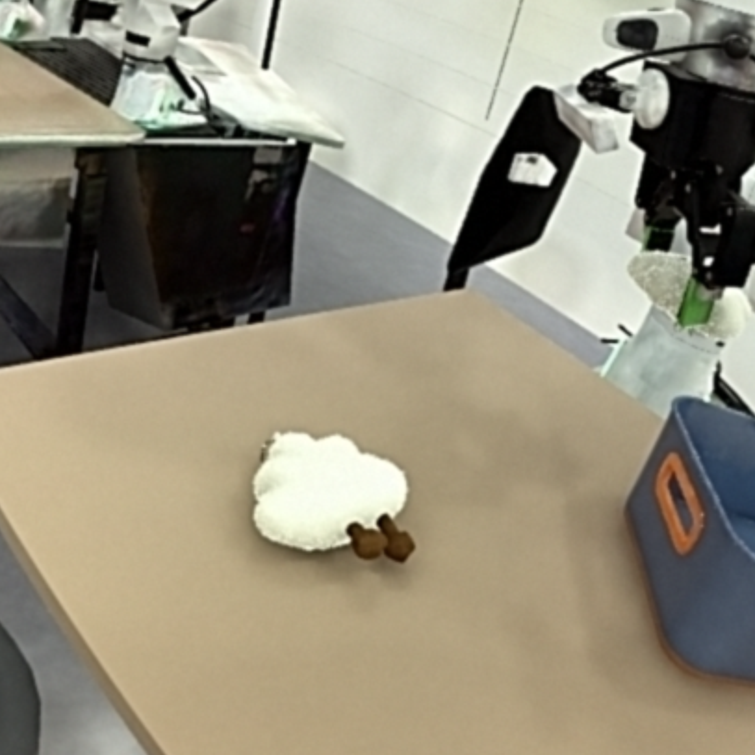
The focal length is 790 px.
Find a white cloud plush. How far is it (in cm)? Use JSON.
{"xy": [310, 512], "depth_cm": 42.5}
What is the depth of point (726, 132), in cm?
43.1
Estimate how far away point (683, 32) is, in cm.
41.9
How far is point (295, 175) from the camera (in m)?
1.714
